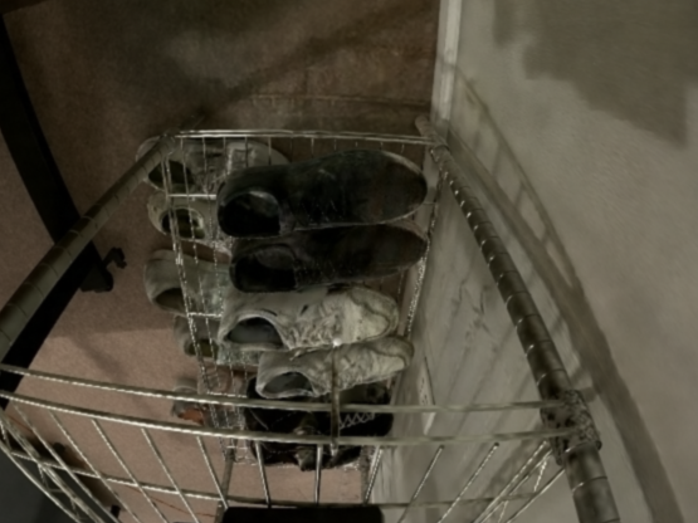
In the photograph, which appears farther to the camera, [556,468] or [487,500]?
[556,468]

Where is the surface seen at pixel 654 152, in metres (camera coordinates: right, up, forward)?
(0.171, 0.061, 0.185)

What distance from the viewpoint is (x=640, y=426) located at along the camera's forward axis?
18.4 cm

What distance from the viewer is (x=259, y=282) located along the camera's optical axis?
1.974 ft

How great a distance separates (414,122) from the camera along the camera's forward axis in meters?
0.671

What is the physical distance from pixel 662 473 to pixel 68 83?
90.5 cm

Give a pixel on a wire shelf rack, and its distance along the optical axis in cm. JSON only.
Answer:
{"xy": [559, 405], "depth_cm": 20.7}

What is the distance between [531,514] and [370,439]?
0.223 metres

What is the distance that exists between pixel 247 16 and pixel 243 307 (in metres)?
0.454

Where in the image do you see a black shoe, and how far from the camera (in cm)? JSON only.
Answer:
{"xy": [342, 182], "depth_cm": 50.7}

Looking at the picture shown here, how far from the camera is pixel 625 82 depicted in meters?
0.202

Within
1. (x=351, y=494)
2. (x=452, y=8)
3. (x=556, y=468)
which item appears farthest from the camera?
(x=351, y=494)

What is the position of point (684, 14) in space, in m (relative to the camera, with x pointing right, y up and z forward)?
(0.175, 0.127, 0.139)

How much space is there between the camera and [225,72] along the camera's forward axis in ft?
1.994

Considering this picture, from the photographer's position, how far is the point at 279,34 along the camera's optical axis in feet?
1.896

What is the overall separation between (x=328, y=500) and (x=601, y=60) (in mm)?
1760

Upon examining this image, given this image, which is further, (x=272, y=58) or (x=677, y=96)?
(x=272, y=58)

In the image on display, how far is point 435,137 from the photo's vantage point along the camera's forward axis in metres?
0.557

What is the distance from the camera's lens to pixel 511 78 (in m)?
0.372
